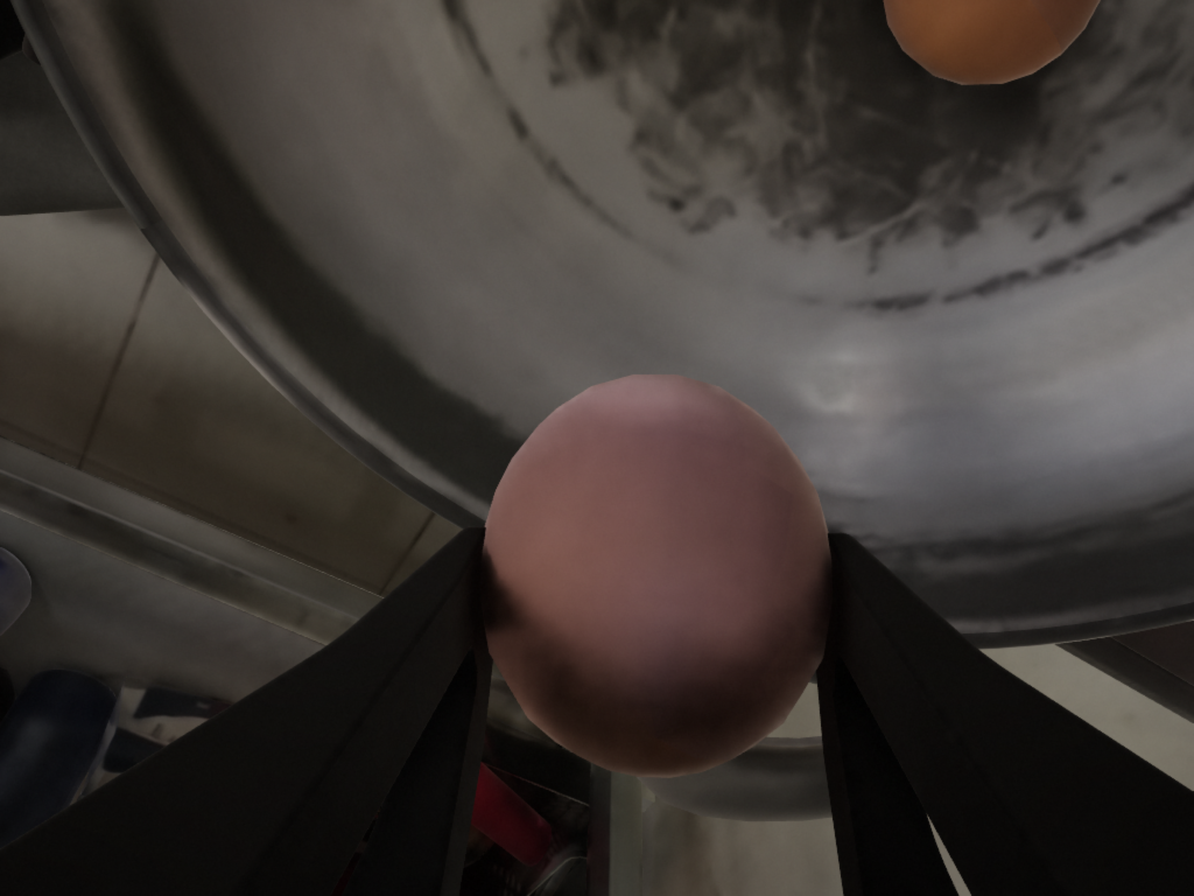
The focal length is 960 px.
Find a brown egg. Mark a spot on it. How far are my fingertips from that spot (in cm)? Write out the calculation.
Where the fingertips would meet: pixel (654, 568), depth: about 11.8 cm
Brown egg: pixel (626, 615), depth: about 9.2 cm
Forward = object depth - fingertip depth = 9.2 - 11.8 = -2.6 cm
Right of the fingertips: about -0.4 cm
Down from the fingertips: about 0.1 cm
Total distance = sqrt(forward^2 + right^2 + down^2) = sqrt((-2.6)^2 + (-0.4)^2 + 0.1^2) = 2.6 cm
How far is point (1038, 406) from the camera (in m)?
0.267
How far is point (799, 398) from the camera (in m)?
0.276
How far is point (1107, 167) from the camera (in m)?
0.247
